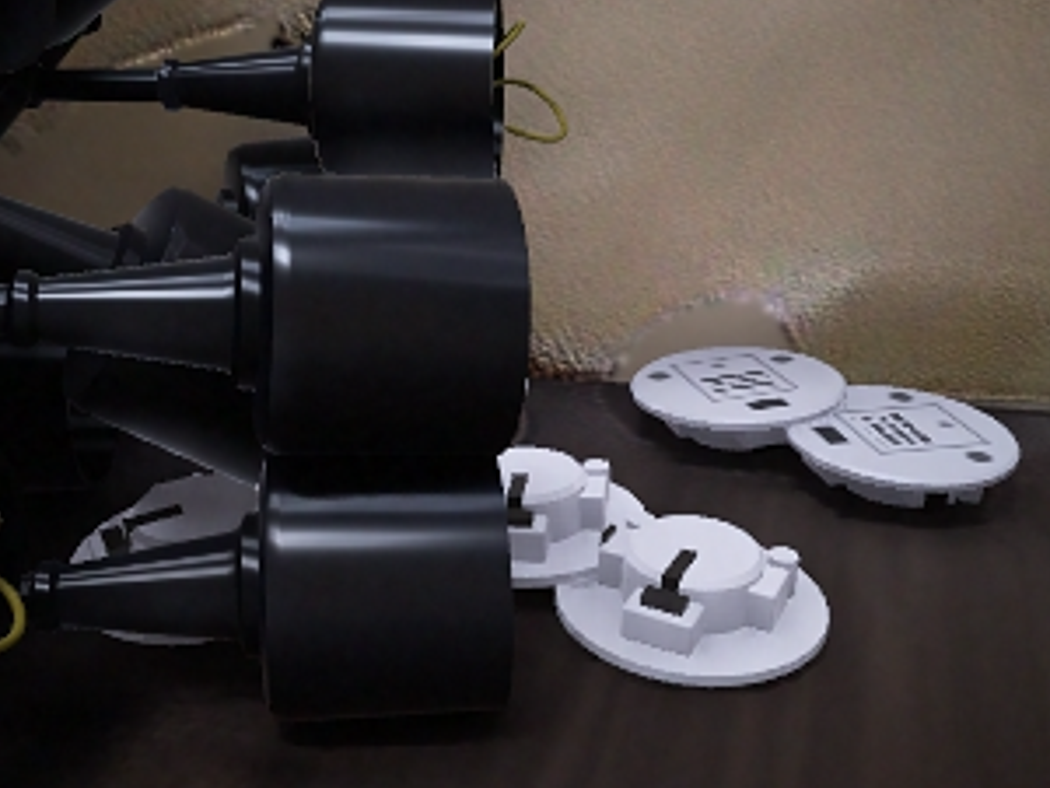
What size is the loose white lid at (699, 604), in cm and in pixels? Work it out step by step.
Physical size ≈ 3.2 cm
Opposite edges: (598, 570), (821, 645)
Size in pixels = √((821 − 598)² + (645 − 570)²) = 235 px
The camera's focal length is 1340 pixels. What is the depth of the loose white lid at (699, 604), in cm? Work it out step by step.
Depth = focal length × physical size ÷ size in pixels = 1340 × 3.2 ÷ 235 = 18.2 cm
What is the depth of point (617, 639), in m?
0.18
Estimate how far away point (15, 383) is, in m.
0.20
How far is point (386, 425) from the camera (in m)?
0.15
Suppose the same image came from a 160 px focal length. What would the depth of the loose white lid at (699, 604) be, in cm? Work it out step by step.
Depth = focal length × physical size ÷ size in pixels = 160 × 3.2 ÷ 235 = 2.2 cm
